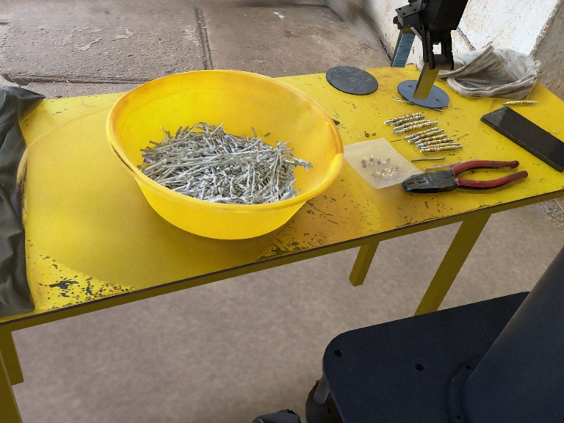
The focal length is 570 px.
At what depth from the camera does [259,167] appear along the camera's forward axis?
0.69 m

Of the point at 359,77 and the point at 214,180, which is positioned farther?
the point at 359,77

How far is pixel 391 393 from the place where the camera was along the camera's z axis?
814mm

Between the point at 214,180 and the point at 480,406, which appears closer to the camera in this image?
the point at 214,180

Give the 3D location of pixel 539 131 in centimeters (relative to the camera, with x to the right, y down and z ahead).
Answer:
(40.6, -12.7, 90.4)

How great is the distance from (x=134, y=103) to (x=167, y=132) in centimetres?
6.6

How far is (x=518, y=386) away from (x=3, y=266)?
0.59 metres

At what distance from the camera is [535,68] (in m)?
1.00

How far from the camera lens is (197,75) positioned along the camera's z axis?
2.384 feet

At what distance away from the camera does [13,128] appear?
68.7 cm

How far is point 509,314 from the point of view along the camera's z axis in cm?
95.9

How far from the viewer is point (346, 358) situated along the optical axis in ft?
2.77

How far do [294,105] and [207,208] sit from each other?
24.1cm

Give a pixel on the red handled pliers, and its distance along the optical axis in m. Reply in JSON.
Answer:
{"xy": [415, 186], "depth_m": 0.747}

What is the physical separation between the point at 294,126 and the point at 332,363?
13.80 inches

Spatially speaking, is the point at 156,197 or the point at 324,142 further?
the point at 324,142

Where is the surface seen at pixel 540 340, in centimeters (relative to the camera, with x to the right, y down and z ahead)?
(29.0, 14.5, 64.3)

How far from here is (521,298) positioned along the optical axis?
991mm

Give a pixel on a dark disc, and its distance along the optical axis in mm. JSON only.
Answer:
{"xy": [351, 86], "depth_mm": 923}
